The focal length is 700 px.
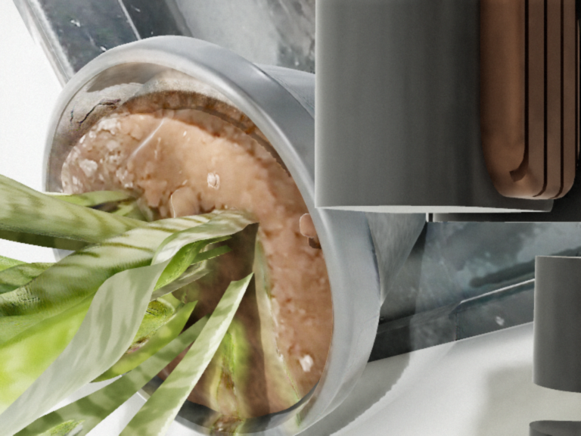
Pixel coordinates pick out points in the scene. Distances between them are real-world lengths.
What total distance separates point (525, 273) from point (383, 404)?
133 millimetres

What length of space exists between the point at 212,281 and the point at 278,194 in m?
0.07

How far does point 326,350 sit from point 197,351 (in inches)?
2.85

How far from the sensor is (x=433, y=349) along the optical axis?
49.7 centimetres

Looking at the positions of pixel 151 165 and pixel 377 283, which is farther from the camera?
pixel 151 165

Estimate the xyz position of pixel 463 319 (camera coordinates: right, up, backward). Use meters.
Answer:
(0.120, -0.070, -0.482)

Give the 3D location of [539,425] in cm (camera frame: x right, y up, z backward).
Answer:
(3.7, -3.1, -10.4)

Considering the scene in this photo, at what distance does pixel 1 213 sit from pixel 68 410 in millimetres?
110

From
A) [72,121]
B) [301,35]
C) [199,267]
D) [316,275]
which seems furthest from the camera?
[301,35]

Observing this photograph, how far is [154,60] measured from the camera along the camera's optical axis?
1.172ft

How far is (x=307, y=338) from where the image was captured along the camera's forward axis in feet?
1.21

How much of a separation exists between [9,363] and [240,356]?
0.557ft

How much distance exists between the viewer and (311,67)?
1.719 ft

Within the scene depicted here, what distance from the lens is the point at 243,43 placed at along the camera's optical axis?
55.6 cm

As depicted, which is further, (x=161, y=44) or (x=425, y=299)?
(x=425, y=299)

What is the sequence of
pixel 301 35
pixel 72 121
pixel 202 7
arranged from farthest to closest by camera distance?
pixel 202 7 → pixel 301 35 → pixel 72 121

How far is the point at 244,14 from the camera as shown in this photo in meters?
0.55

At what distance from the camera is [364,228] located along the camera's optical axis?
0.34m

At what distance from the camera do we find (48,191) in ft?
1.50

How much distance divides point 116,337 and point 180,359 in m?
0.20

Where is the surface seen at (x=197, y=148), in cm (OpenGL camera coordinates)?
(-5.3, 4.0, -39.8)

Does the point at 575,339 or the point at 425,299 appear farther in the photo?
the point at 425,299

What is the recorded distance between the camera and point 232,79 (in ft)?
1.09
